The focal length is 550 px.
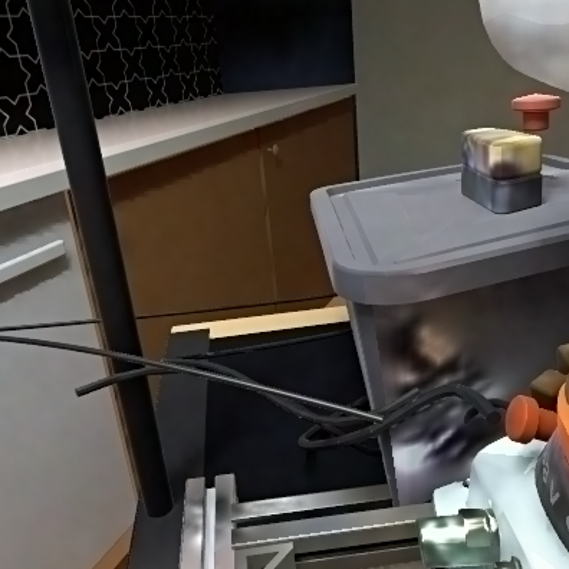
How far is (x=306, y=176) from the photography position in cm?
189.5

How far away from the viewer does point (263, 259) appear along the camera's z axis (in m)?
1.683

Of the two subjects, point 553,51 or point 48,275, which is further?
point 48,275

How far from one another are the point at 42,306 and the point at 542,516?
89.3cm

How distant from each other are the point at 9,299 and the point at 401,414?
76.7 centimetres

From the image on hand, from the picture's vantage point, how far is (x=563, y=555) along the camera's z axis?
0.823ft

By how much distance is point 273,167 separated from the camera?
1.678 meters

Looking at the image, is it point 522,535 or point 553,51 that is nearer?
point 553,51

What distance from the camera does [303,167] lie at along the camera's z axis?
6.129 ft

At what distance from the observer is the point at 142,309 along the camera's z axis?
1.216 m

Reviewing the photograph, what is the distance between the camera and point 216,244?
144.5cm

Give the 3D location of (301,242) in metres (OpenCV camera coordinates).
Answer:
(0.054, -0.150, 1.909)

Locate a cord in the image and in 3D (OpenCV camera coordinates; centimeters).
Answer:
[219,368], at (-4.4, 5.5, 37.3)

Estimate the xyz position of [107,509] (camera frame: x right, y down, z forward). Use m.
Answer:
(-0.375, 0.469, 1.183)

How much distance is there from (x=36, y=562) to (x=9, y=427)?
28.0 cm

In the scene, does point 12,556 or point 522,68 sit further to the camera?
point 12,556

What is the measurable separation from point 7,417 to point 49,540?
28.0cm

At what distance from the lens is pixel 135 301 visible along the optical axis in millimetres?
1192
